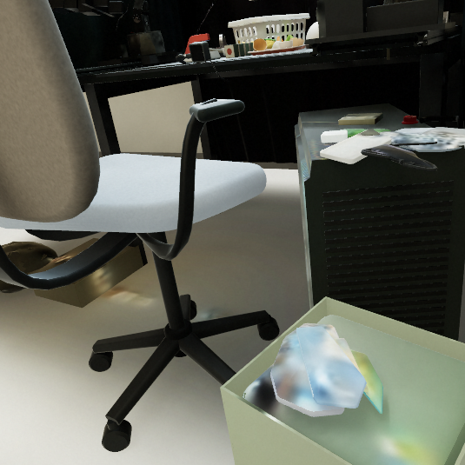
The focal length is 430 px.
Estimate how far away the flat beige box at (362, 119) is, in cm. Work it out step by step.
True size: about 8.9 cm
Opposite edges: (340, 119), (380, 119)
Size in the image = 380 - 340 = 40 px
Distance = focal length * true size / size in the image = 430 * 8.9 / 40 = 95.7 cm
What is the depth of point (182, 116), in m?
3.11
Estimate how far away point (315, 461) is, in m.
0.51
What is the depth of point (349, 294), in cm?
81.0
